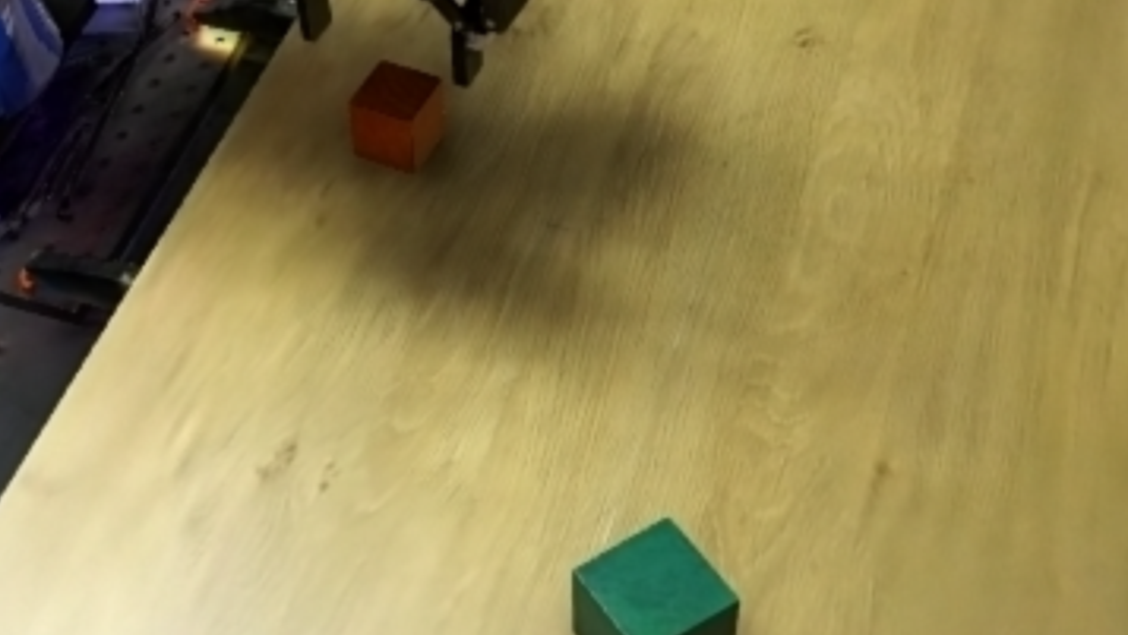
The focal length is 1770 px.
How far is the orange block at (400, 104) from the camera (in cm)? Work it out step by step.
Real span: about 5.4 cm
Edge pixels: (380, 163), (412, 70)
Span in the image = sqrt((412 - 380)^2 + (163 - 70)^2) = 98 px
Distance from the camera = focal length * real span / span in the image = 1770 * 5.4 / 98 = 97.5 cm
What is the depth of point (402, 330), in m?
0.899
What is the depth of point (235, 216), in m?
0.960
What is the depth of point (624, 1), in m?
1.054
